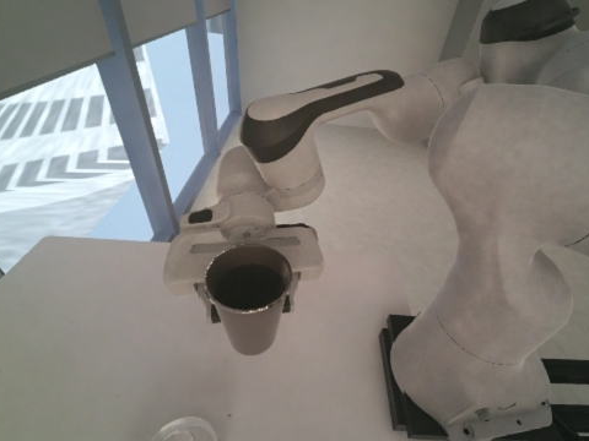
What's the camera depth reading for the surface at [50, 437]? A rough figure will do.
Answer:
About 39 cm.
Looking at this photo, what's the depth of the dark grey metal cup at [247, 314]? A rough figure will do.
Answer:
About 28 cm.
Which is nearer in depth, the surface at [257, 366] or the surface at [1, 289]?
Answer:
The surface at [257, 366].
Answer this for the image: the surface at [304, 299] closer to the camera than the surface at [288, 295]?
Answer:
No.
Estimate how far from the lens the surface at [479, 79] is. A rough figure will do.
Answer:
About 43 cm.
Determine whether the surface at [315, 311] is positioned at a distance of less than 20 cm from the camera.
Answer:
No.
